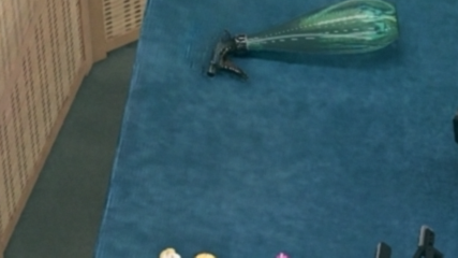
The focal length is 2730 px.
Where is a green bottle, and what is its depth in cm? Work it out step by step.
Pixel: (306, 32)
Opposite edges: (210, 60), (396, 17)
Span in pixels = √((396 - 210)² + (60 - 17)²) = 191 px
Physical span ≈ 30.7 cm
Distance = focal length × physical span / span in pixels = 2730 × 30.7 / 191 = 438.8 cm
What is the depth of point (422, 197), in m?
4.252
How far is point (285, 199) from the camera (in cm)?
423.7
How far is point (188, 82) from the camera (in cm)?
437.2
